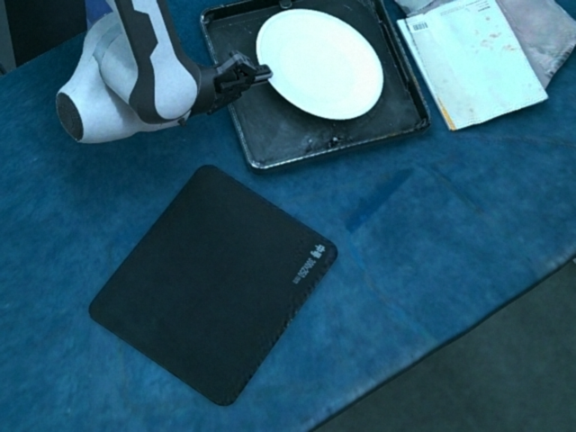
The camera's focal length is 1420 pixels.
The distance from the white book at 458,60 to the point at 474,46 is 0.03 m.
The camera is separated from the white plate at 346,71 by 2.19 m.
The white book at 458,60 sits 2.21 m from the camera.
